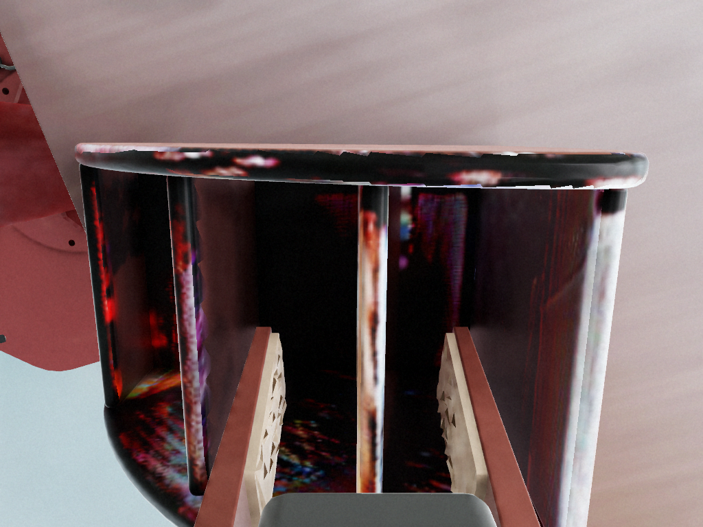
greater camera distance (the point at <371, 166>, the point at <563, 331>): The point at <563, 331>
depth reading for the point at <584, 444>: 11.5 centimetres
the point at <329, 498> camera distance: 5.3 centimetres
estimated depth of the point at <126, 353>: 19.9 centimetres
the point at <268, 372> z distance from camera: 11.6 centimetres
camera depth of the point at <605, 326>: 10.9 centimetres
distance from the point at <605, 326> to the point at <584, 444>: 2.7 centimetres
